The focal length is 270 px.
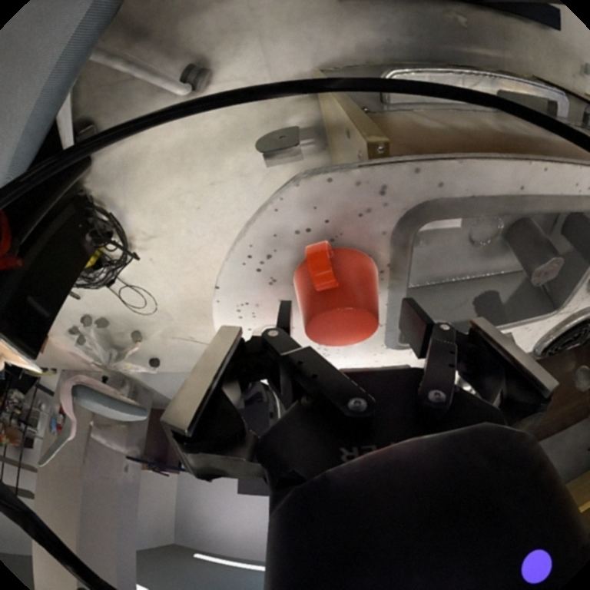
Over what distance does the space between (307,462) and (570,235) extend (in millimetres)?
339

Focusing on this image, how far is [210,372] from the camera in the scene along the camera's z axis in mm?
87

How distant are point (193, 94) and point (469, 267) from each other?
0.671 metres

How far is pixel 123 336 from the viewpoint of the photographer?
1.426 m

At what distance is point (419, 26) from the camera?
34.9 centimetres

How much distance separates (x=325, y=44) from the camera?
0.416 metres

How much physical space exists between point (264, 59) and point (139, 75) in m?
0.272

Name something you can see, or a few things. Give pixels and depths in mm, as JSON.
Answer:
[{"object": "chair", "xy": [99, 393], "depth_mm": 1105}, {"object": "dark grey cylinder", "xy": [547, 262], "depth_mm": 176}]

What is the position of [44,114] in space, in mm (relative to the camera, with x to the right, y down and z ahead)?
(-254, -183, 147)

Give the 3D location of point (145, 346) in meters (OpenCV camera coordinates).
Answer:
(-0.929, 0.318, 1.506)

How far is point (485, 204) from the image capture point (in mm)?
131

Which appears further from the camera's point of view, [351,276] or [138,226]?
[138,226]

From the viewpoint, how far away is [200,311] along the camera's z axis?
120.1 cm

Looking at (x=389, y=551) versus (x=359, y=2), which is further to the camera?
(x=359, y=2)

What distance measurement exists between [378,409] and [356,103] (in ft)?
0.837

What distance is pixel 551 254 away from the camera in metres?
0.175

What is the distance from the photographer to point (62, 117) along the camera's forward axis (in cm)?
36.6
